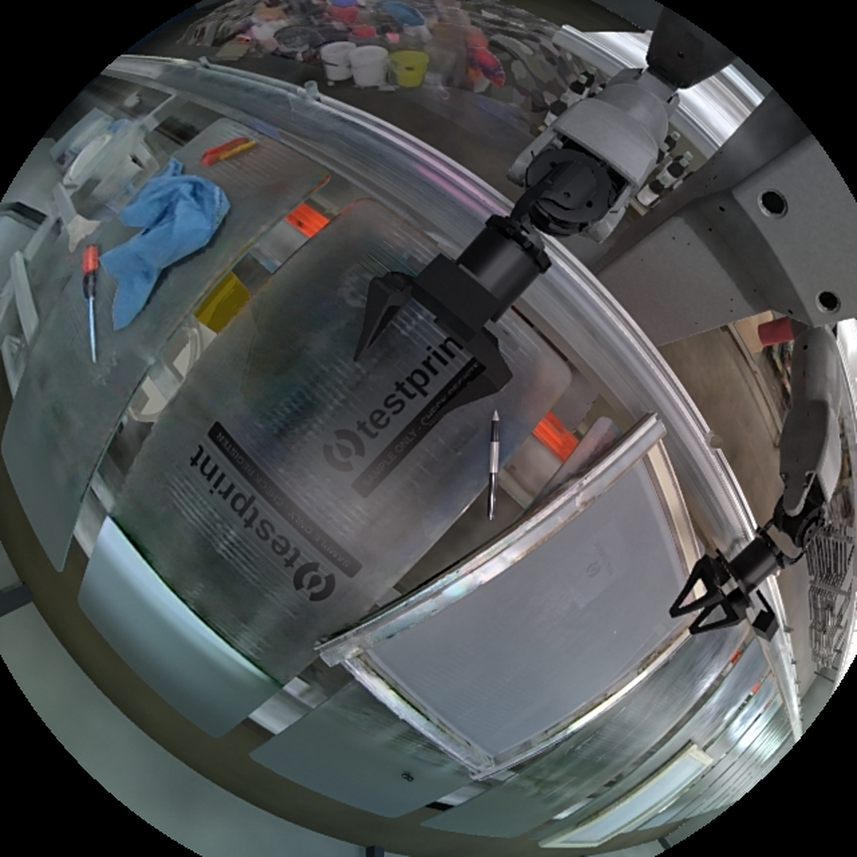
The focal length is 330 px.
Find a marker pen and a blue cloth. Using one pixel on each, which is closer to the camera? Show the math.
Marker pen: pixel (493, 486), depth: about 40.5 cm
Blue cloth: pixel (184, 201), depth: about 34.9 cm
Compare the depths: 34.9 < 40.5
Closer: blue cloth
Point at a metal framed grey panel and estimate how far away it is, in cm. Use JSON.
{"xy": [470, 662], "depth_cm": 41.0}
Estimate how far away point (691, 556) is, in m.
0.423
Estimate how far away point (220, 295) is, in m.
0.939
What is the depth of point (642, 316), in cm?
48.0
